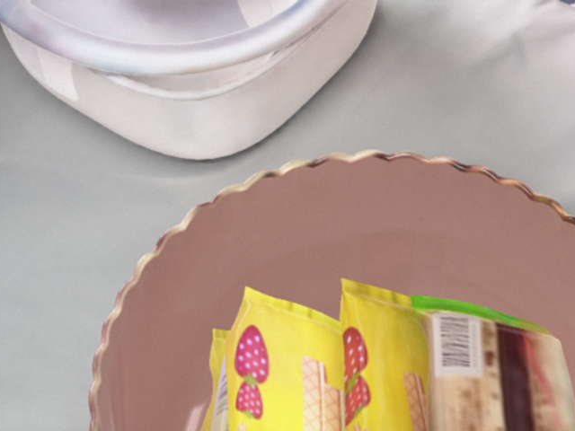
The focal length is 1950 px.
Does the surface at (537, 151) or the surface at (557, 339) sit farther from the camera? Reply in plain English.
That's the surface at (537, 151).
Does the surface at (471, 102) or the surface at (347, 284) sit farther from the camera? Reply in plain English.
That's the surface at (471, 102).
Give me the depth of the white basin at (184, 132). Measure in centimetres. Reply in plain English.
It's about 86.4 centimetres away.
Along the viewing direction, how far away is the surface at (9, 39) (centimetres)? Reply in plain English.
Close to 91.2 centimetres.
Report the depth value at the surface at (246, 147). Measure in centimetres. Reply in plain English.
89.1 centimetres, roughly.
Depth estimate for the surface at (454, 65), please. Measure in centimetres. Reply in plain English.
92.7 centimetres or so.
